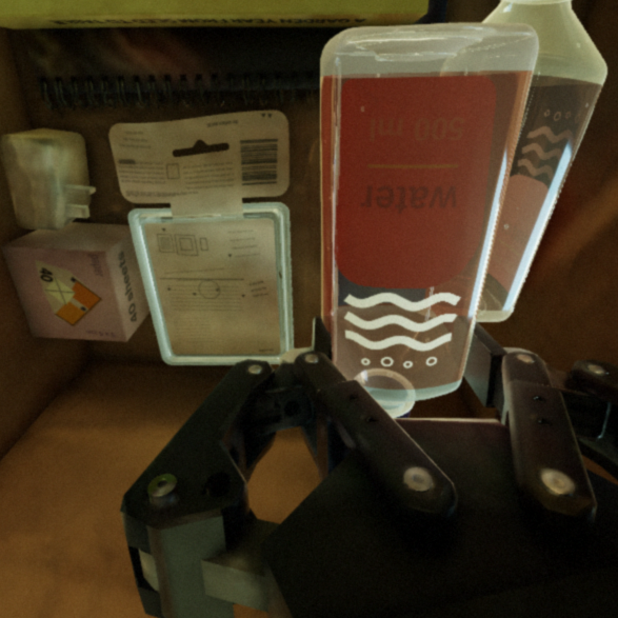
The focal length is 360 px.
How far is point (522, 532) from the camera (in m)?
0.063
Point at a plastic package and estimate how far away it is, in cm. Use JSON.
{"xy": [245, 311], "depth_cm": 24.7}
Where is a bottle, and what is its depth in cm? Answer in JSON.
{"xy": [395, 159], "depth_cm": 10.4}
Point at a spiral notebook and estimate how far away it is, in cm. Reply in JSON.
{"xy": [270, 64], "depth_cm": 18.9}
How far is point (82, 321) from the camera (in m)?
0.224
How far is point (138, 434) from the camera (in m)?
0.237
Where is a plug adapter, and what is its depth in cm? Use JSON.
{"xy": [40, 197], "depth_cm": 19.1}
